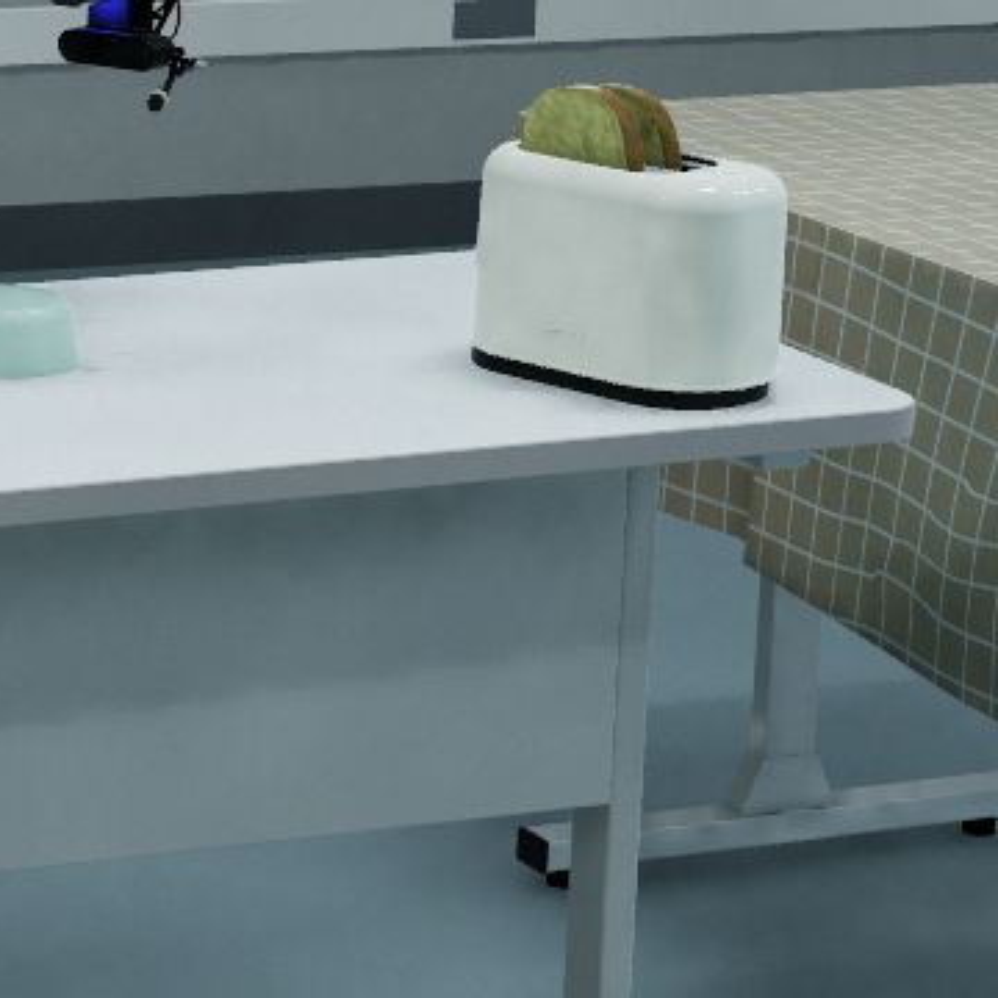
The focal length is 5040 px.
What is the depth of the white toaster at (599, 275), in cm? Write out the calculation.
Real span ≈ 22.5 cm
Edge pixels: (476, 268), (781, 287)
Span in pixels = √((781 - 476)² + (287 - 268)²) = 306 px
Depth = focal length · real span / span in pixels = 5040 · 22.5 / 306 = 370.6 cm
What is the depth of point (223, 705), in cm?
370.9
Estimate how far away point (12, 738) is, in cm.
364.6
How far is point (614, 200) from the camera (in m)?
3.57
